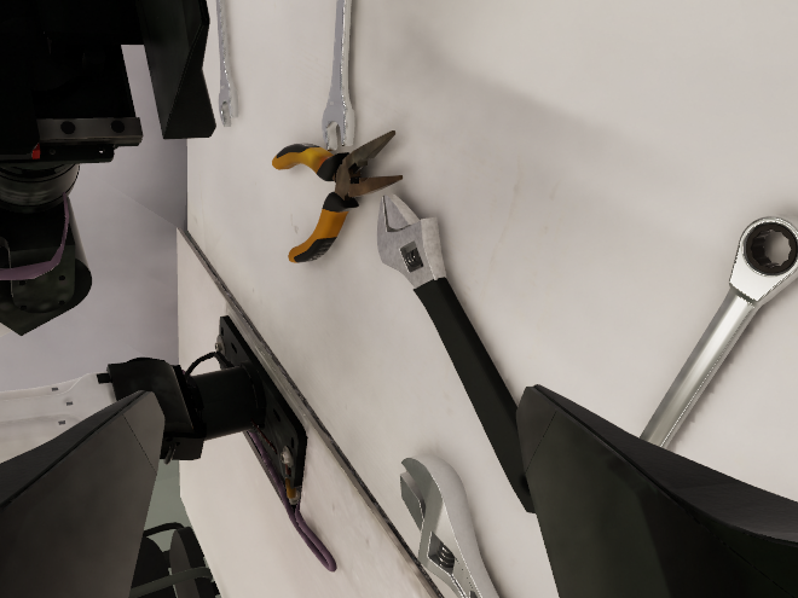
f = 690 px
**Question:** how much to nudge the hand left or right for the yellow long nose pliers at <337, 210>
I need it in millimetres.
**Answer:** 12 millimetres right, more or less.

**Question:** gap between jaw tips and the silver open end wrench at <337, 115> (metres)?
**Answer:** It's 0.325 metres.

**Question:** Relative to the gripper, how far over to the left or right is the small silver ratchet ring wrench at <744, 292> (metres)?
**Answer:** Best guess: 0.135 metres right.

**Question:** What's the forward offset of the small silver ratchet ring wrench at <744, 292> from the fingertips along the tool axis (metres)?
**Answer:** Something like 0.066 metres.

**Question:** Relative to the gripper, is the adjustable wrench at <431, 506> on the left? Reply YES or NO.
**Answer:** NO

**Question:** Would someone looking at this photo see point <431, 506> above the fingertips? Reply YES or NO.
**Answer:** NO.

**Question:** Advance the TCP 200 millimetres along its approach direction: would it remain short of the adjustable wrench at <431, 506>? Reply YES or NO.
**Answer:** NO

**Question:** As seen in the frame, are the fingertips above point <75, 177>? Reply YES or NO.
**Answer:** NO.

